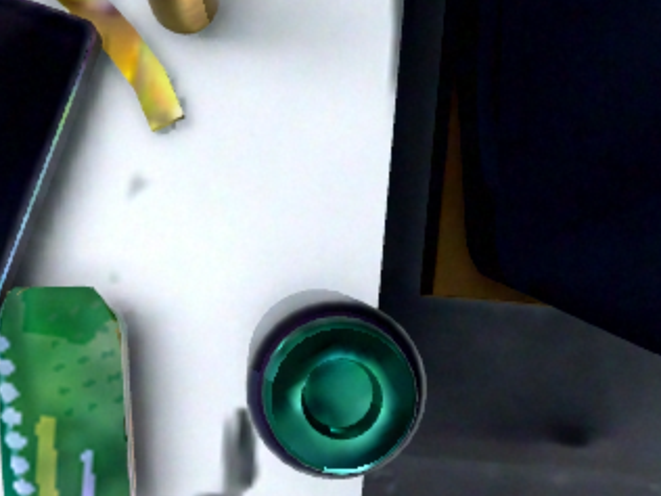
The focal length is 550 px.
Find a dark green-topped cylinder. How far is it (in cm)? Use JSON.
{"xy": [331, 419], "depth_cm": 16.5}
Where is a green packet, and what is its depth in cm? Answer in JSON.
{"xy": [88, 461], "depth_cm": 23.6}
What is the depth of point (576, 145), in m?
0.644
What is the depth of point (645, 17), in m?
0.579
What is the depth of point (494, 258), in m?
0.727
